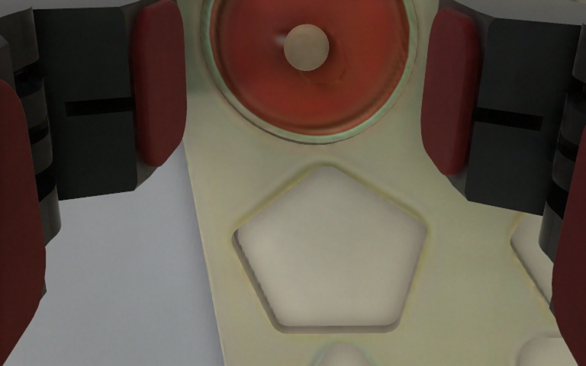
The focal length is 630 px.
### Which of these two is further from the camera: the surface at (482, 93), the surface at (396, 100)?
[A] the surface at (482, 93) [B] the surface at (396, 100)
[B]

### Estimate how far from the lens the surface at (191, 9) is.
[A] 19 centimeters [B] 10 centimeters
[A]

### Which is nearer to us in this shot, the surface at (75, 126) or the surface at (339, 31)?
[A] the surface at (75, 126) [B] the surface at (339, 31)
[A]

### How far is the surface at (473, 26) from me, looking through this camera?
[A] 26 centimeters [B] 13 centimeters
[B]

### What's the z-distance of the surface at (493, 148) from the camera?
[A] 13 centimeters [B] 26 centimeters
[A]

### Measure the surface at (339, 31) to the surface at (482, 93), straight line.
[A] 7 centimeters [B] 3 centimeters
[A]

